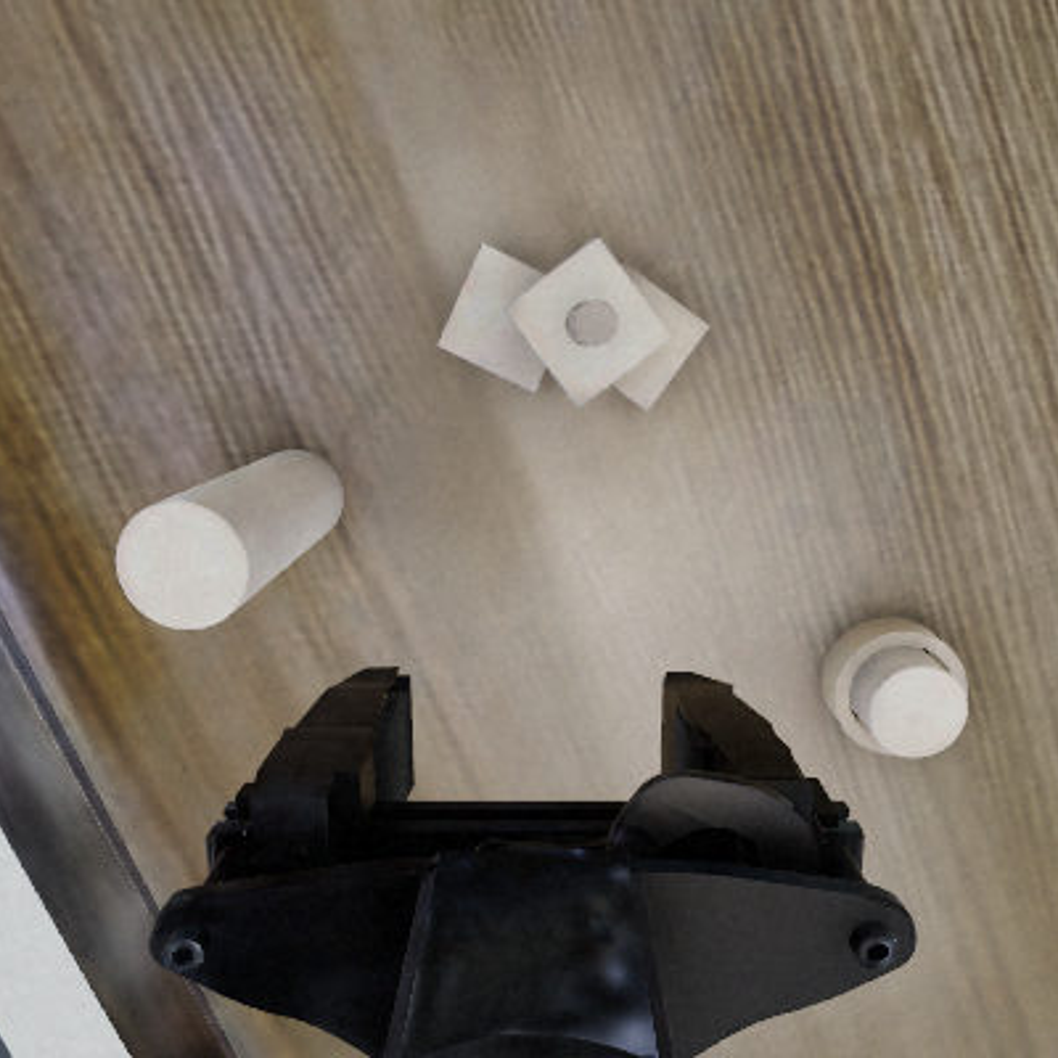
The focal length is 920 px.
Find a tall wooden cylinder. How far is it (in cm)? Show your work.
Pixel: (215, 546)
Edges: (205, 484), (258, 590)
Span in pixels = √((258 - 205)² + (590 - 484)²) = 119 px
Real span ≈ 2.8 cm
Distance from the camera = focal length · real span / span in pixels = 920 · 2.8 / 119 = 21.6 cm
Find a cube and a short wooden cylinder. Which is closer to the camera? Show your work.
Cube: pixel (599, 363), depth ≈ 22.3 cm
Short wooden cylinder: pixel (913, 704), depth ≈ 26.9 cm
Comparison: 22.3 < 26.9
Closer to the camera: cube
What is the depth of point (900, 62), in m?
0.261
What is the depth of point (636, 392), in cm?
25.3
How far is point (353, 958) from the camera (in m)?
0.122
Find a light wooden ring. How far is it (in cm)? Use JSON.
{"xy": [842, 654], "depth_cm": 28.8}
